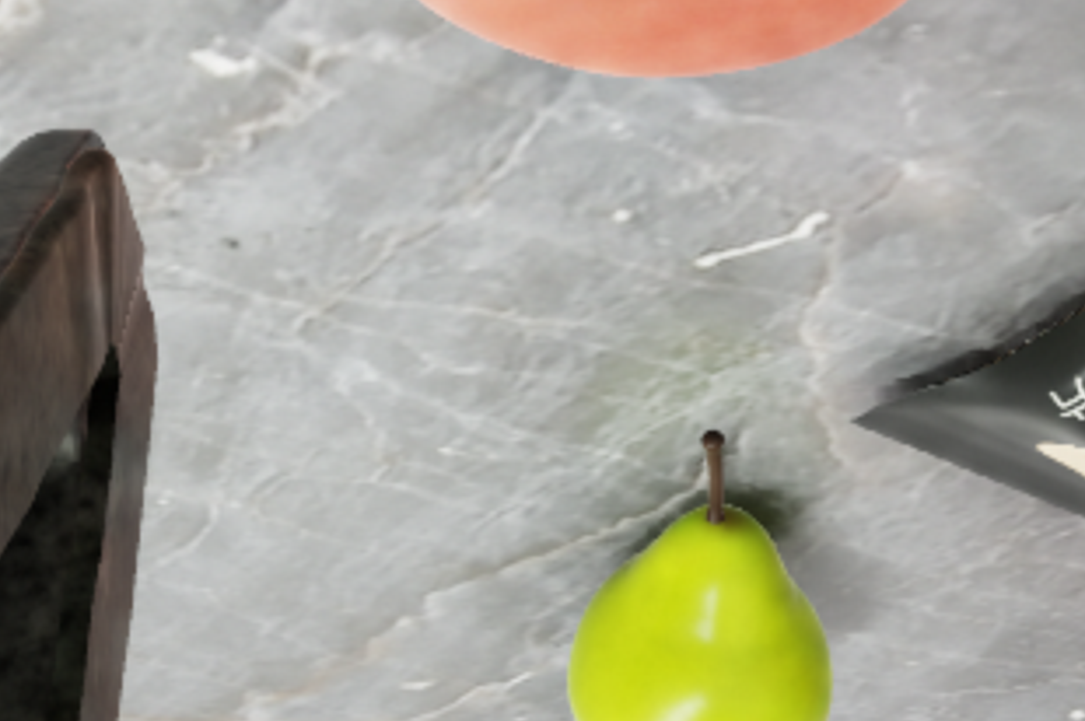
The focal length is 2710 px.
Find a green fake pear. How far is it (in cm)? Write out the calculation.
Pixel: (645, 670)
Endpoints: (569, 696), (790, 581)
Size in the image = √((790 − 569)² + (696 − 581)²) = 249 px
Real size ≈ 2.9 cm
Distance from the camera = focal length × real size ÷ size in the image = 2710 × 2.9 ÷ 249 = 31.6 cm
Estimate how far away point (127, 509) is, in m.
0.146
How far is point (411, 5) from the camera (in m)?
0.242
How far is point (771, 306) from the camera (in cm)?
28.2
